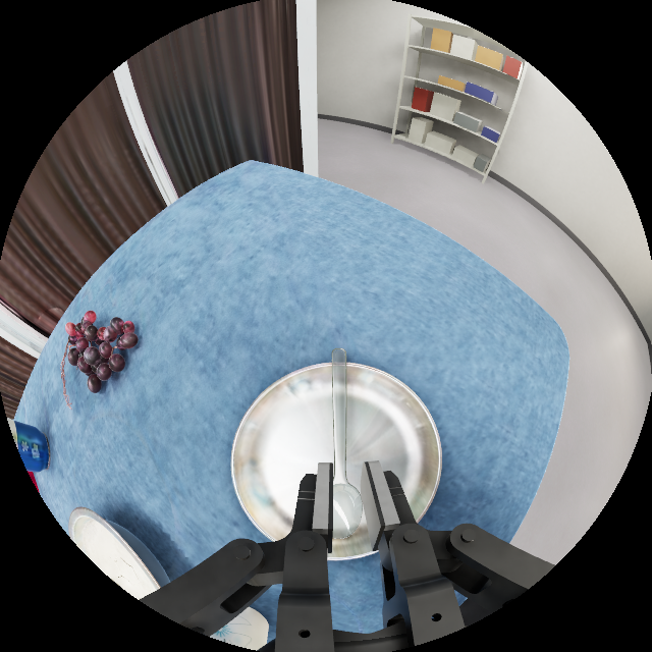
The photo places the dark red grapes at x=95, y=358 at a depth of 14 cm.
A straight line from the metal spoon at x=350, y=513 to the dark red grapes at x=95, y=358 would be 25 cm long.
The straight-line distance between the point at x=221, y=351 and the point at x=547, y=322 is 35 cm.
